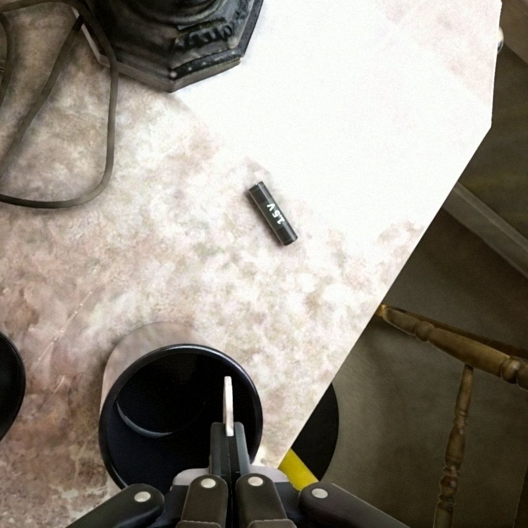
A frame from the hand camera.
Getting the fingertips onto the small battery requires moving 29 millimetres to the right, 86 millimetres up and 168 millimetres forward.
